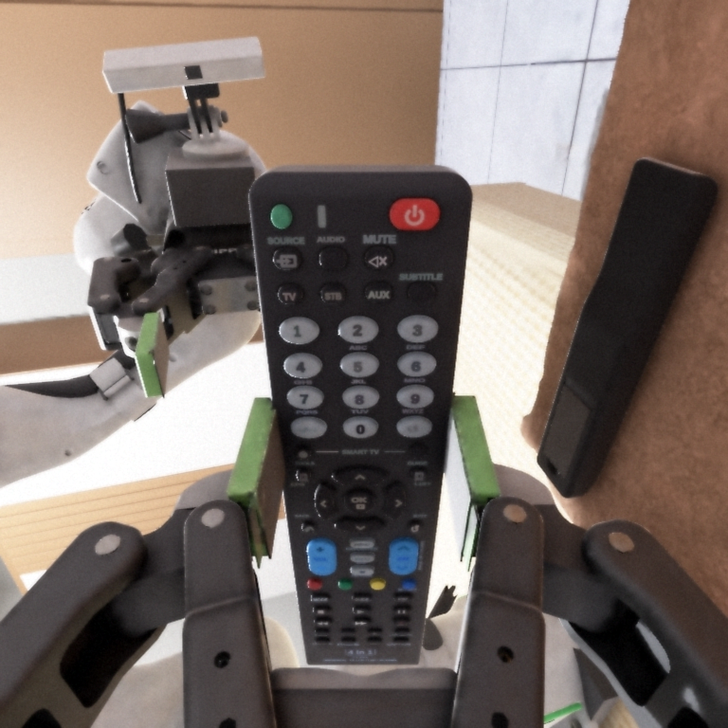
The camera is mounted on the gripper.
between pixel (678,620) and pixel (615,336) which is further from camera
The more distant is pixel (615,336).
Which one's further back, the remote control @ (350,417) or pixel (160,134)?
Pixel (160,134), I'd say.
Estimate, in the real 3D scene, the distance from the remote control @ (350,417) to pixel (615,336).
Just about 21.7 centimeters.
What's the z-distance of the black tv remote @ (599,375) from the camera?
30.2 centimeters or so.
